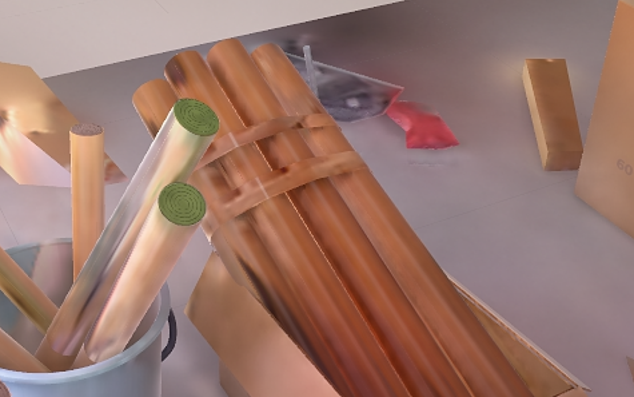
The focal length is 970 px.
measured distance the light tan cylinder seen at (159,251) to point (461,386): 0.56 metres
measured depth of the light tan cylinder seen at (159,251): 1.21 metres
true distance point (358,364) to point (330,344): 0.06 metres
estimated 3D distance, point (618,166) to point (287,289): 1.06 metres
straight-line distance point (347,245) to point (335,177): 0.17 metres
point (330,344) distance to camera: 1.57 metres
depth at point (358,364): 1.54 metres
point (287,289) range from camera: 1.62 metres
